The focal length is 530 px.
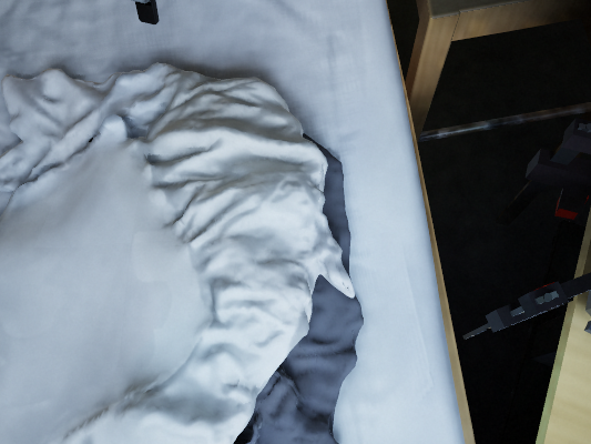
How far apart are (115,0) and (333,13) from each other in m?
0.293

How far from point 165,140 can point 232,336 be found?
0.757 ft

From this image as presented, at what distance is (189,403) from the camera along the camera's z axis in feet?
1.567

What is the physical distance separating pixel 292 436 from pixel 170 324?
0.156 m

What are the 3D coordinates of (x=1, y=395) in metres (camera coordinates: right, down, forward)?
(-0.285, 0.168, 0.524)

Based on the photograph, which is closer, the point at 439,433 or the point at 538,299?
the point at 538,299

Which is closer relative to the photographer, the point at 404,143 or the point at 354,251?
the point at 354,251

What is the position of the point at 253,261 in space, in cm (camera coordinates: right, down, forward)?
(-4.0, 3.8, 50.9)

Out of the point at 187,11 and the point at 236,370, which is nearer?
the point at 236,370

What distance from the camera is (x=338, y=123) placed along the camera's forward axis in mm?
638

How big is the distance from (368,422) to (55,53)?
59.6 centimetres

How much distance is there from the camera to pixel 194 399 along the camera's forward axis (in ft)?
1.586

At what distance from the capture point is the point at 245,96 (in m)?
0.612

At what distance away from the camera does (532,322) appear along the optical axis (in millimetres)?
1138

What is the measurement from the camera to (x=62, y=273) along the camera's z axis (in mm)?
558

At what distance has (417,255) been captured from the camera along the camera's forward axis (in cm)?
58.6

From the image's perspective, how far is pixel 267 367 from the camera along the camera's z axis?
19.91 inches
